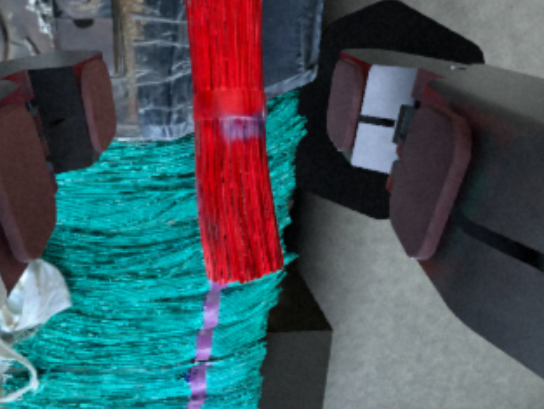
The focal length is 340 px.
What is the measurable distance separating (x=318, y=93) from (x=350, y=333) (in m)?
1.081

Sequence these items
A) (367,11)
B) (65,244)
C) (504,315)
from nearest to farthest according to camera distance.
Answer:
(504,315)
(65,244)
(367,11)

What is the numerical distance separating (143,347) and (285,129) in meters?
0.256

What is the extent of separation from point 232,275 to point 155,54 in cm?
16.2

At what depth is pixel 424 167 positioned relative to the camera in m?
0.073

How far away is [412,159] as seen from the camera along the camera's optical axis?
0.257 ft

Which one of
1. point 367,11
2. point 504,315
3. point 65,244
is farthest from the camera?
point 367,11

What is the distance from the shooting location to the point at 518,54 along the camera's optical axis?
1313mm

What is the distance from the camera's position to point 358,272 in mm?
1460

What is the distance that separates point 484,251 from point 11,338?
0.378 metres

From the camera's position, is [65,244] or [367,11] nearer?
[65,244]

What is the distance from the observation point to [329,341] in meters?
1.015

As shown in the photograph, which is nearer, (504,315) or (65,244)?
(504,315)

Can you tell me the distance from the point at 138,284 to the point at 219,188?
0.174 meters

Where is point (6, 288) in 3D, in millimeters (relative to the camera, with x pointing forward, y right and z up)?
(55, -50, -15)

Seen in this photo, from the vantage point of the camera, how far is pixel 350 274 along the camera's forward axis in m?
1.453

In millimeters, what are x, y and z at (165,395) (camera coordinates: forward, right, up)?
(357, -121, -208)

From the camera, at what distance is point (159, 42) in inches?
8.94

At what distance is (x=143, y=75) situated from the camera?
231 mm

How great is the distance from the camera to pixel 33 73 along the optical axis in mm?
86

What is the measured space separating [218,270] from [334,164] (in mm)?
821

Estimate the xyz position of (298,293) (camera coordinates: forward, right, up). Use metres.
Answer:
(1.163, 0.062, -0.295)
